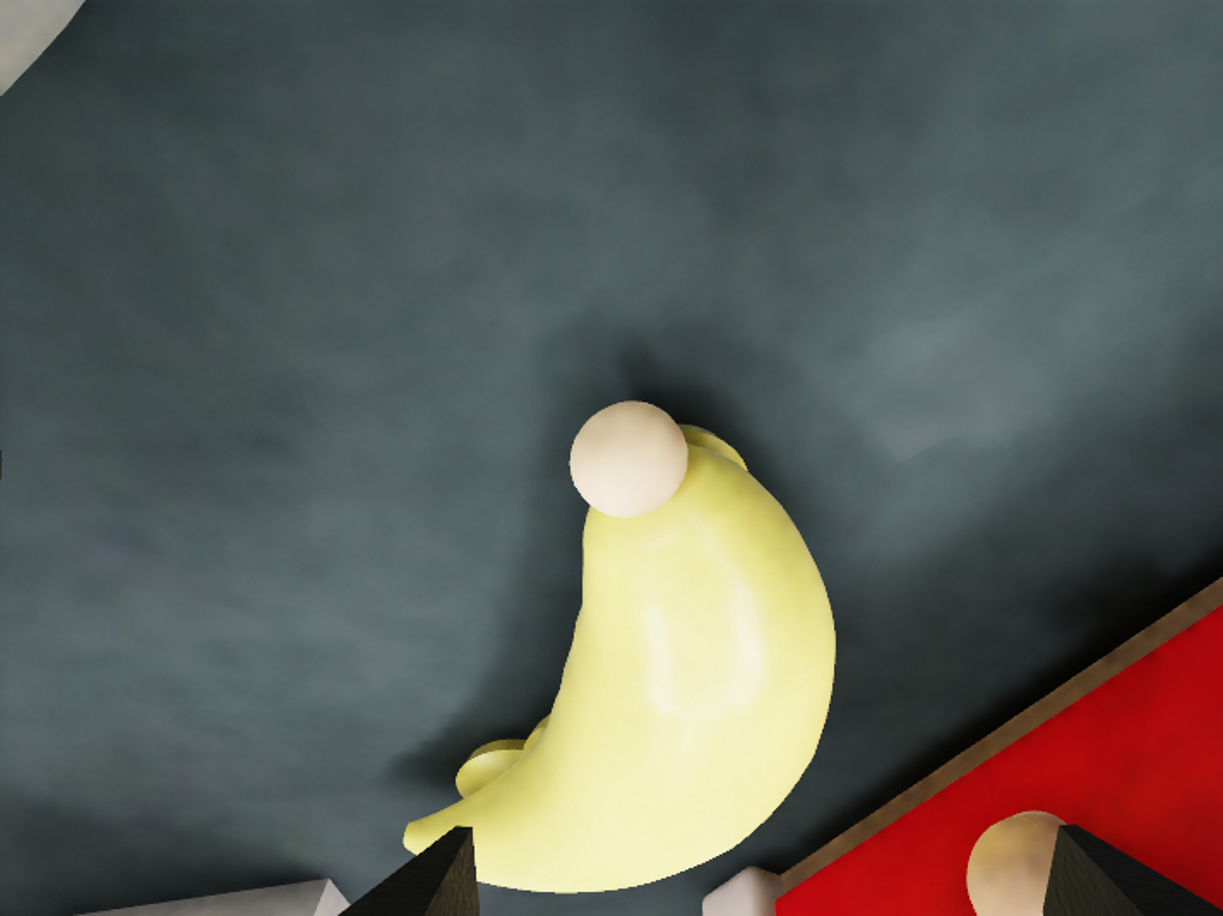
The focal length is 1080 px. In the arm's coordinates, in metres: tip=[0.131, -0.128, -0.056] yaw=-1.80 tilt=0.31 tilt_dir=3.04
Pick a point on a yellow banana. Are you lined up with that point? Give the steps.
Yellow banana: at (686, 541)
Spot straight below the gripper: (734, 655)
Gap right in the picture: about -0.005 m
Gap up in the picture: about 0.012 m
Picture right, in the arm's axes = (cos(yaw), sin(yaw)) = (cos(-1.80), sin(-1.80)) = (-0.227, -0.974)
Picture up, in the arm's axes = (-sin(yaw), cos(yaw)) = (0.974, -0.227)
Move = gap right * picture right + gap up * picture up = -0.005 * (-0.227, -0.974) + 0.012 * (0.974, -0.227) = (0.013, 0.002) m
New position = tip + move = (0.131, -0.128) + (0.013, 0.002) = (0.144, -0.126) m
Length of the move = sqrt(0.013^2 + 0.002^2) = 0.013 m
Lined up (within 0.02 m)? 0.013 < 0.02, so yes
